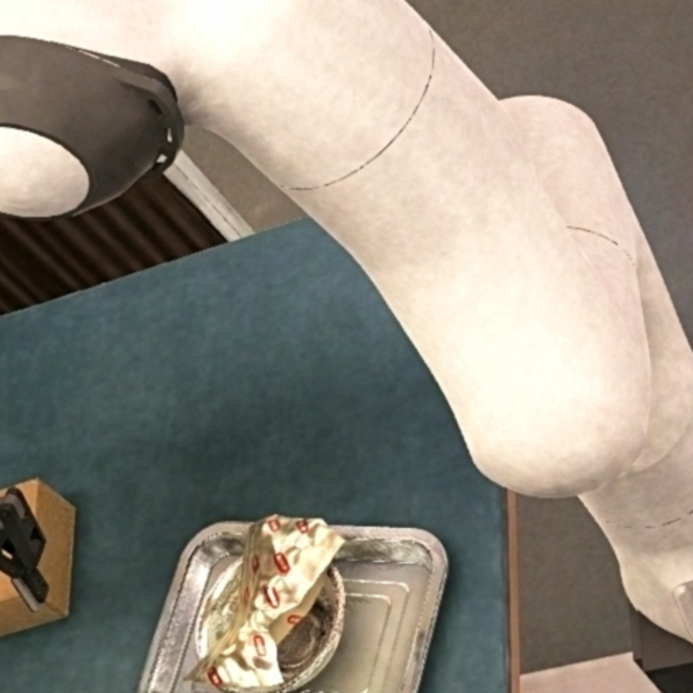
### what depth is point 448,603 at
The camera is 1.35 metres from point 448,603.

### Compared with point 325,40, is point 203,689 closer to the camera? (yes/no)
no

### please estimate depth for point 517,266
About 0.92 metres from the camera.

